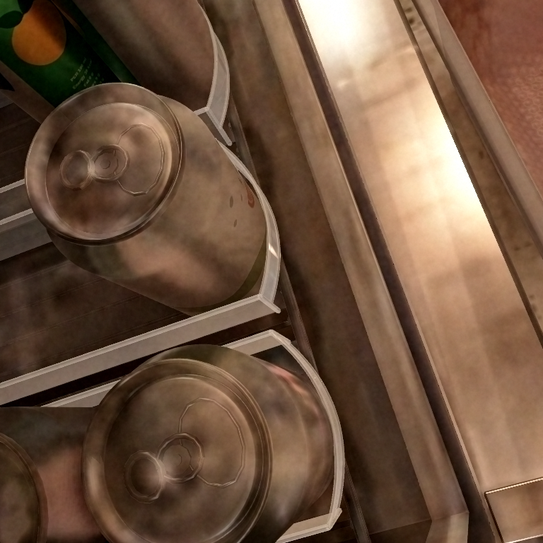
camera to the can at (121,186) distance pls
18.1 cm.
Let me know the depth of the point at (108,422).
16.7 cm.
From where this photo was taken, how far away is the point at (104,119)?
18.9 cm.
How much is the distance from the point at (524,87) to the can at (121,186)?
73.9 cm.
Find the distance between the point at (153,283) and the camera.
20.3 cm.
